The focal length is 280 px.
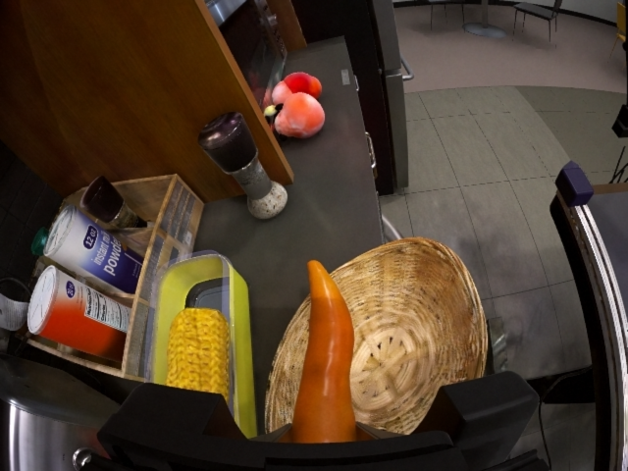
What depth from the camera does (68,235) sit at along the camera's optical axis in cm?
23.9

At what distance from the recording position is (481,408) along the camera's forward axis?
0.119 feet

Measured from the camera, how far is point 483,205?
120.9 centimetres

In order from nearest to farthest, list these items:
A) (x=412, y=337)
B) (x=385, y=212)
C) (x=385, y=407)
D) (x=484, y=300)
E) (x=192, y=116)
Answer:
(x=385, y=407) < (x=412, y=337) < (x=192, y=116) < (x=484, y=300) < (x=385, y=212)

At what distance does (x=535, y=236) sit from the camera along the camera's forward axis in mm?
1041

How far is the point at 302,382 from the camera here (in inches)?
5.14

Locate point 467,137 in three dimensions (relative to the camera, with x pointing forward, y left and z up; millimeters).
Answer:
(1451, -933, 593)

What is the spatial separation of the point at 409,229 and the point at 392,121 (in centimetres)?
51.7

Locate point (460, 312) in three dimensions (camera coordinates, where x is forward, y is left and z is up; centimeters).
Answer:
(21.5, -12.8, -6.7)

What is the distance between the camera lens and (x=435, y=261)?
0.772 ft

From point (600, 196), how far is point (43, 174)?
3.183ft

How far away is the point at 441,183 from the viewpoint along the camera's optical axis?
4.409 ft

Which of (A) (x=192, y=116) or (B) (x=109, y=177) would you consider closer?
(A) (x=192, y=116)

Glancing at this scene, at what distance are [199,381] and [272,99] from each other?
508 mm

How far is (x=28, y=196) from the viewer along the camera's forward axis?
1.117ft

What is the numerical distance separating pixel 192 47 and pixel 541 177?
5.535 feet

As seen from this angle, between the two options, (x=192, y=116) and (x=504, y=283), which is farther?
(x=504, y=283)
